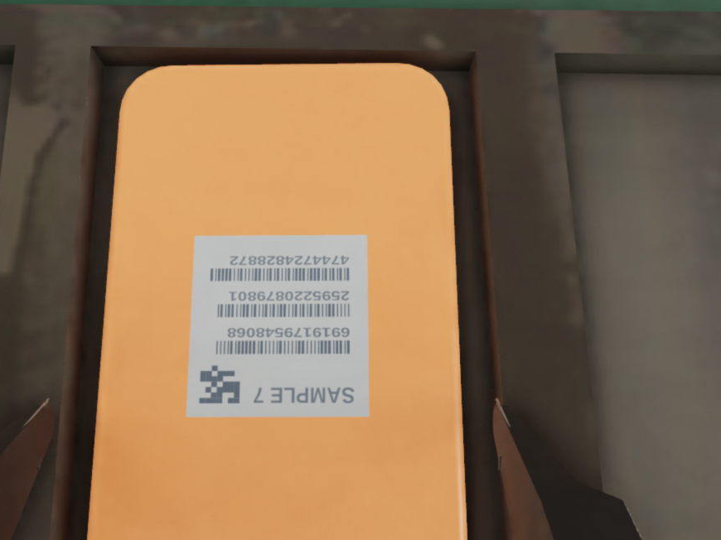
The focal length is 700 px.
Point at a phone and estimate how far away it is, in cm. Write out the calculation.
Pixel: (319, 207)
Edge pixels: (103, 320), (458, 320)
Span in pixels = 458 - 103 = 355 px
Real span ≈ 7.6 cm
Depth = focal length × real span / span in pixels = 700 × 7.6 / 355 = 15.0 cm
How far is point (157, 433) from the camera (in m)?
0.14
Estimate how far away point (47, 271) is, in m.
0.15
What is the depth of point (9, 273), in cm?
15.3
